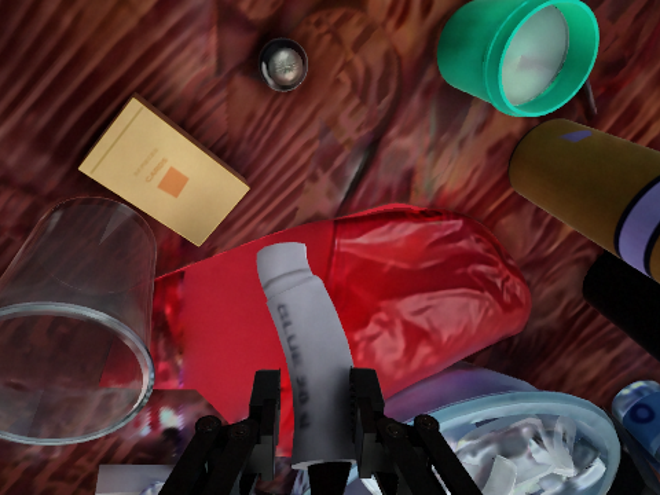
How far is the small dark cylinder at pixel [281, 65] from where the picture was taken?
Answer: 0.259 m
How much distance separates the camera from the green cup at pixel [523, 81]?
Answer: 0.272 m
From the camera, how far is the blue water bottle at pixel [649, 414]?
Answer: 0.549 m
Compare the depth of the clear container at pixel [79, 378] and the small white tube at pixel [316, 406]. Which is farther?
Answer: the clear container
Tell me if the yellow card box at pixel [140, 145] is beyond 0.5 m from the camera. Write 1 for yes and 0 for no.
Answer: 0
With the spot at pixel [508, 36] as zero, what's the depth of the spot at pixel [623, 270]?
Answer: 0.189 m
